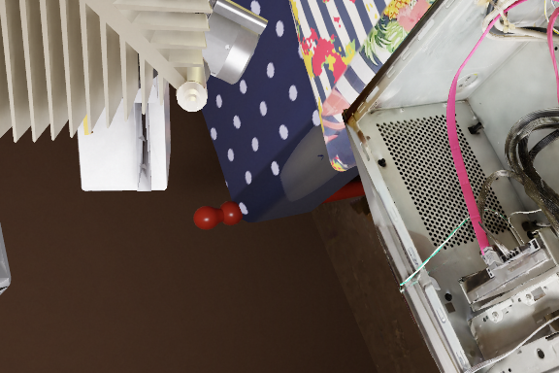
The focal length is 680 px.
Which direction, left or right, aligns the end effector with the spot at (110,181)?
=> Left
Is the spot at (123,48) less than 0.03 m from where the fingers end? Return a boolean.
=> False
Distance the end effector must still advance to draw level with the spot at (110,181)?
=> About 256 mm
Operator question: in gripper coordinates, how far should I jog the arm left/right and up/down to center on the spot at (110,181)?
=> Left 119 mm, down 81 mm
